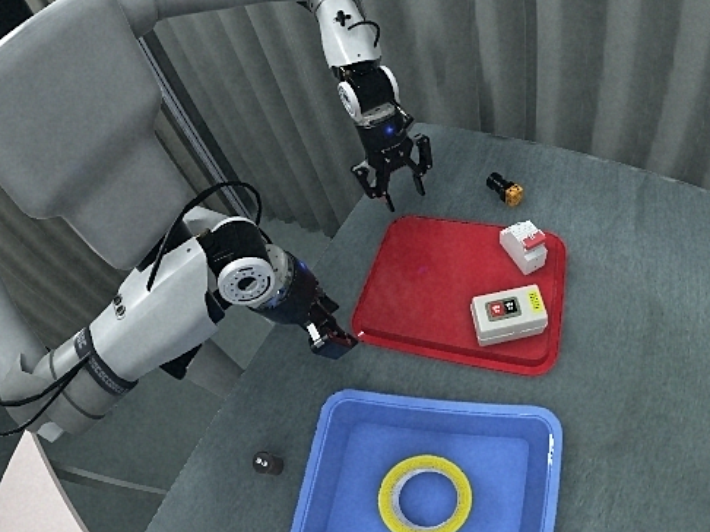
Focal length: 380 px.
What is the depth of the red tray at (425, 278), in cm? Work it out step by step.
Real size ≈ 31.4 cm
Edges: (366, 281), (562, 306)
Apparent size = √((562 - 366)² + (306 - 281)²) = 198 px
Distance = focal length × real size / apparent size = 380 × 31.4 / 198 = 60.3 cm
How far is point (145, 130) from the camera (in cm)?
43.8
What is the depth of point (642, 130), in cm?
65.1
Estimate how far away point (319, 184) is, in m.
1.49
